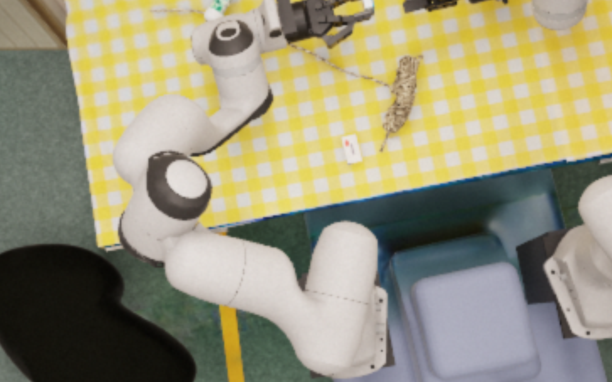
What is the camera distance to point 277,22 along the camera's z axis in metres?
1.685

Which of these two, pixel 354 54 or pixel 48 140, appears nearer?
pixel 354 54

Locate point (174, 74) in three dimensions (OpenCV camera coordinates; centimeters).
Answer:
(-28.5, -25.2, 195.4)

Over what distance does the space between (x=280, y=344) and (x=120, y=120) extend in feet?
3.085

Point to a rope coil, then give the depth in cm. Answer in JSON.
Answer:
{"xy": [403, 81], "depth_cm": 188.1}

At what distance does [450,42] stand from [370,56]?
16.8 cm

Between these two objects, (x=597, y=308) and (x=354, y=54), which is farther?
(x=354, y=54)

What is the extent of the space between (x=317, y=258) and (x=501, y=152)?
56.7cm

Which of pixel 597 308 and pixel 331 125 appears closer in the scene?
pixel 597 308

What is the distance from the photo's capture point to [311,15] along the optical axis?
1.761 m

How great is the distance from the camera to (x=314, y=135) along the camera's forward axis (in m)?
1.919

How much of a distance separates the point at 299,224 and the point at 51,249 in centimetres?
71.0

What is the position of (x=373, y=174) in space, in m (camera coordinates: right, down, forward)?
(0.138, -0.035, 1.896)

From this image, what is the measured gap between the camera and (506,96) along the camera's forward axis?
1907 mm

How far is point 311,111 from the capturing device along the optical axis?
192.7 cm

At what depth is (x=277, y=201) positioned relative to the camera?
6.230 feet

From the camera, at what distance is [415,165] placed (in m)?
1.894

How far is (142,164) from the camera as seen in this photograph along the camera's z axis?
1432 millimetres
